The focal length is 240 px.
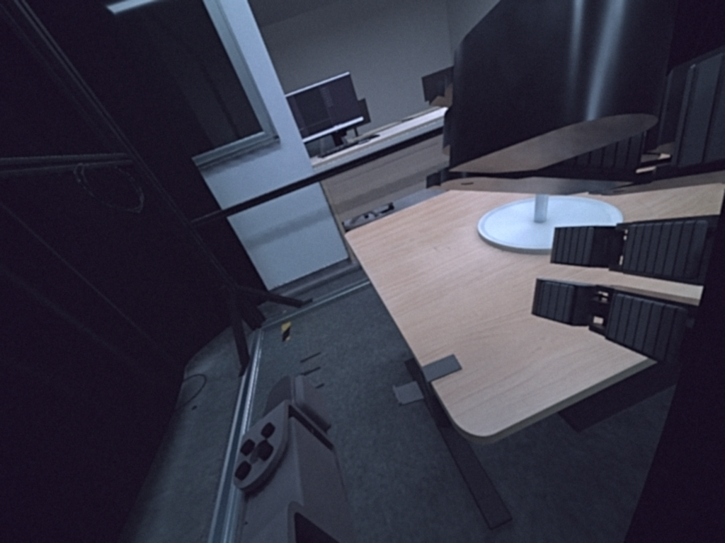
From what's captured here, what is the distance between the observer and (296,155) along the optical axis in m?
1.415

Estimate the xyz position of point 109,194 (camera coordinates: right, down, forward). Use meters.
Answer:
(-1.085, -0.332, 1.020)

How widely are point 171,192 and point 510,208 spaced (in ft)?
4.558

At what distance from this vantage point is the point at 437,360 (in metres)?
0.279

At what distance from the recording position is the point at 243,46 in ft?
3.780

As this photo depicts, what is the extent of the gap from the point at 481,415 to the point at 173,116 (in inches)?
67.37

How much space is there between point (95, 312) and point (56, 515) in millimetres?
658

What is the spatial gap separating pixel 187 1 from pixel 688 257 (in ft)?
5.765

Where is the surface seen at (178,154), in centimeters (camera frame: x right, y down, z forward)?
(-83.7, -53.4, 108.4)

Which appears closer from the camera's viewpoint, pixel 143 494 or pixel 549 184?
pixel 549 184

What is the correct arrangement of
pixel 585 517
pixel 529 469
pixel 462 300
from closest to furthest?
pixel 462 300 → pixel 585 517 → pixel 529 469

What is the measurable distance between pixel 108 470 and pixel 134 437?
10.7cm

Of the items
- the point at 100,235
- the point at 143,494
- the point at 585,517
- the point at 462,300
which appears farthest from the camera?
the point at 100,235

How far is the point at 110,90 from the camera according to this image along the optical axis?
92.6cm

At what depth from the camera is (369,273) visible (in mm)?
484

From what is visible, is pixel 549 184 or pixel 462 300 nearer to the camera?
pixel 549 184

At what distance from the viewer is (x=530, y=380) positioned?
231 millimetres

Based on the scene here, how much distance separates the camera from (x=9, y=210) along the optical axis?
0.853 metres

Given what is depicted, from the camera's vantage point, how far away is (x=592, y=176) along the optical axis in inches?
2.20

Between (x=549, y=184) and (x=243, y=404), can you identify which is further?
(x=243, y=404)

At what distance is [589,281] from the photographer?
0.304 metres

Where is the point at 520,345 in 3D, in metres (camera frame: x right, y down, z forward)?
(0.175, 0.082, 0.263)

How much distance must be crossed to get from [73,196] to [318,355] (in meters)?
1.222
